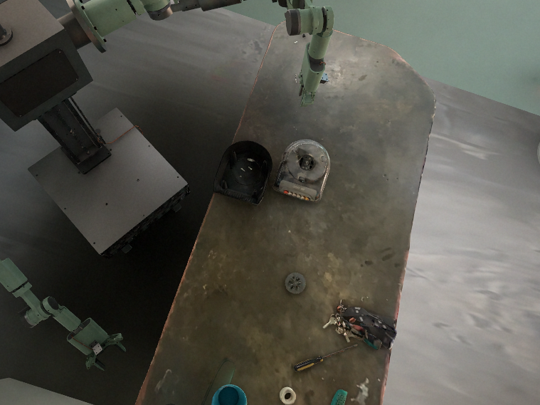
The depth at the grey round disc located at column 297, row 285 is 1107mm.
Between the point at column 173, row 175 and the black base cover located at column 242, row 181, the greater distance from the camera belongs to the point at column 173, row 175.
The camera sees the keys located at column 375, row 327 at a depth of 1095mm.
